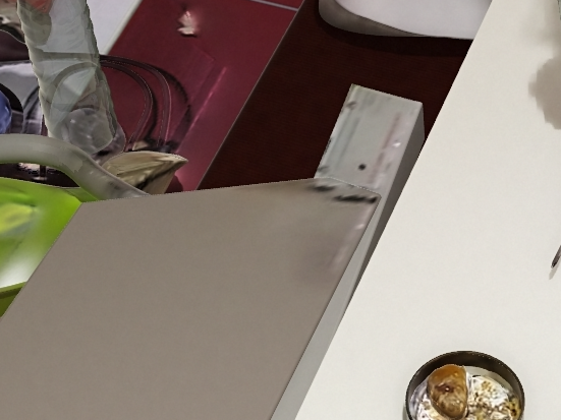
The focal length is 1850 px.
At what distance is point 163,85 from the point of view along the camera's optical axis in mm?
1659

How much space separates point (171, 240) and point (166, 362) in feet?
0.304

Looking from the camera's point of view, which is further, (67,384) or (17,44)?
(17,44)

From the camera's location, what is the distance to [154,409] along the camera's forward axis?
1.083 metres

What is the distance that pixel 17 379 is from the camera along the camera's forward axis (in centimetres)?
110.3

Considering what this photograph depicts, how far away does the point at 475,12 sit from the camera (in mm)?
1557

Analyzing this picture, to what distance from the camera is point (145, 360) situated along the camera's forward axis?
43.50 inches

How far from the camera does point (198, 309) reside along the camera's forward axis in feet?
3.694

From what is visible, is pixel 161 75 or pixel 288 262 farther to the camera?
pixel 161 75

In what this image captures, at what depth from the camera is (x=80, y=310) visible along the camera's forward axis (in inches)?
44.56

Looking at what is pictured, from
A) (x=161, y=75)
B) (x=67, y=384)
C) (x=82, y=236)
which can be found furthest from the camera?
(x=161, y=75)

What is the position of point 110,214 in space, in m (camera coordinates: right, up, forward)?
(-0.108, -0.003, 1.179)

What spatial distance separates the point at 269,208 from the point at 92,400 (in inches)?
6.84

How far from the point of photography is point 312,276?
44.72 inches

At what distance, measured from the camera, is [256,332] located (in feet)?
3.649

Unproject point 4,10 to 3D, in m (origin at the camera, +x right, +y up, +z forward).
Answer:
(-0.256, 0.185, 1.712)

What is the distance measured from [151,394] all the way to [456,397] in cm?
18.5

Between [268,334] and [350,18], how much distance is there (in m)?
0.533

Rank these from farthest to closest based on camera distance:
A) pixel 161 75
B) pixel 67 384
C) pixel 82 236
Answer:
pixel 161 75, pixel 82 236, pixel 67 384

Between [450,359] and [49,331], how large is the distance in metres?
0.250

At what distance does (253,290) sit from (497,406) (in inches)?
7.16

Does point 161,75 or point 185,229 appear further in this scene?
point 161,75

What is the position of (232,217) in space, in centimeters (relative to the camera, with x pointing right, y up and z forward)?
(-3.0, -0.5, 117.0)
